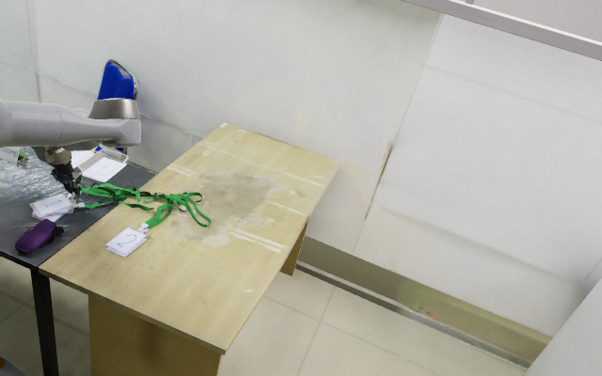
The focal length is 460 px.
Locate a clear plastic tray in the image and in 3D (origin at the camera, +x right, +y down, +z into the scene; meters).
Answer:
[98, 170], at (-0.759, -0.065, 1.707)

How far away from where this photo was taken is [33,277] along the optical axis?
4.463 feet

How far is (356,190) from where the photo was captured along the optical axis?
223.0 cm

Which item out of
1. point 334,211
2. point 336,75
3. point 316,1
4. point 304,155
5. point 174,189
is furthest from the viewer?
point 334,211

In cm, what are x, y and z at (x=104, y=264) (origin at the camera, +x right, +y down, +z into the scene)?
(-57.6, 22.5, 133.8)

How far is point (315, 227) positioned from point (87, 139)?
1.537 metres

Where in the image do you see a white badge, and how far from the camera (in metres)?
(43, 209), 1.452 metres

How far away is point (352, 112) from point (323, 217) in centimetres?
58.5

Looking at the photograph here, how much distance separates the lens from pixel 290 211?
69.71 inches

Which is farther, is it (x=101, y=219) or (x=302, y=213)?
(x=302, y=213)

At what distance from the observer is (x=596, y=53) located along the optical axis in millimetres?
1603

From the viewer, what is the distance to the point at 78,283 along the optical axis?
1.261 meters

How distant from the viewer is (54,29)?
2.364m

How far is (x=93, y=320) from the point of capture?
1.436 metres

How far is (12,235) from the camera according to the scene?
135.1 cm

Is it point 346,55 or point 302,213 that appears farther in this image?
point 346,55

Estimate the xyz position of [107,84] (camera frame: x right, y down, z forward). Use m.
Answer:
(-0.975, -0.524, 2.299)

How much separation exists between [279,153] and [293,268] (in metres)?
0.683

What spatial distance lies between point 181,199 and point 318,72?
841 millimetres
